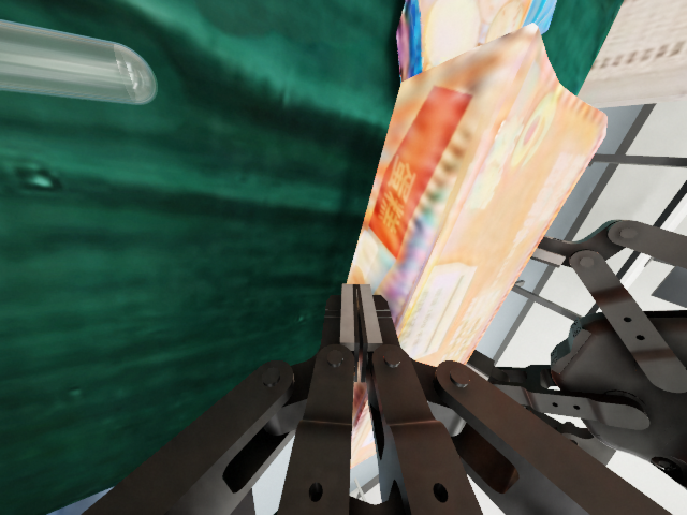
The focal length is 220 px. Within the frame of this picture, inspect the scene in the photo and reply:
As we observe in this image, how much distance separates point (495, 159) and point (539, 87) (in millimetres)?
26

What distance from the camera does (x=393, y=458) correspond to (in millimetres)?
47

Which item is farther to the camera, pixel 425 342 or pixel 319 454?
pixel 425 342

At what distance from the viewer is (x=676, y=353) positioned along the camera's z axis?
0.329ft

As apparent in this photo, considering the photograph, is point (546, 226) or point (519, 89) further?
point (546, 226)

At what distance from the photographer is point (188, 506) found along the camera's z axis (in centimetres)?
4.4

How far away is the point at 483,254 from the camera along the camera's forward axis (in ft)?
0.335

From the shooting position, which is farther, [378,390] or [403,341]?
[403,341]

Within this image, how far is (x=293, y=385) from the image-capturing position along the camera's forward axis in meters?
0.063

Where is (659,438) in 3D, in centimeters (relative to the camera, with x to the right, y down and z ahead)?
(15.5, 8.8, 10.7)

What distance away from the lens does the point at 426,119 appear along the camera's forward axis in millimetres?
84

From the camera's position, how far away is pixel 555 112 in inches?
3.24

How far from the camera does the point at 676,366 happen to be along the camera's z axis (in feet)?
0.314

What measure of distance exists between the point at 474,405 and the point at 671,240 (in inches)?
4.95

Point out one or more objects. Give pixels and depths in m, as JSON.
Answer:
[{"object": "glass tube", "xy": [104, 76], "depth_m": 0.080}, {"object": "orange cardboard box", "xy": [507, 158], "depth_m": 0.077}]

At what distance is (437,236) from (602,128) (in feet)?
0.309

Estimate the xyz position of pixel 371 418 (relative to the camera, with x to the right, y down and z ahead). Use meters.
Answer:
(0.009, 0.053, 0.072)

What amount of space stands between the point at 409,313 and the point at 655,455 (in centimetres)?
14.7
